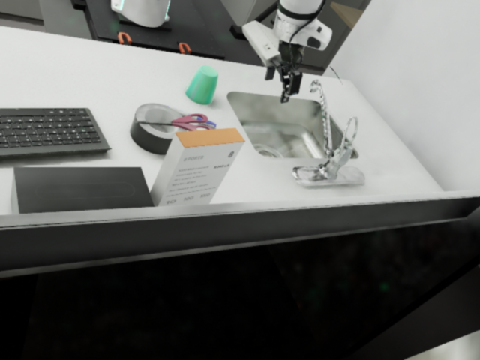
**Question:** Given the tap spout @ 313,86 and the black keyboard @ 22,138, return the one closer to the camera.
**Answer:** The black keyboard

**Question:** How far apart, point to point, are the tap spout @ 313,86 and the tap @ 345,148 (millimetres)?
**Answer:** Around 218 millimetres

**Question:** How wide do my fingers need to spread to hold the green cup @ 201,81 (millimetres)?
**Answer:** Around 68 millimetres

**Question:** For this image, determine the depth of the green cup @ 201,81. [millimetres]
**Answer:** Around 1081 millimetres

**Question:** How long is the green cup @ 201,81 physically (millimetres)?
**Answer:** Around 99 millimetres

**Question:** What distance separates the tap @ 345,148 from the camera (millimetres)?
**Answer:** Around 1051 millimetres

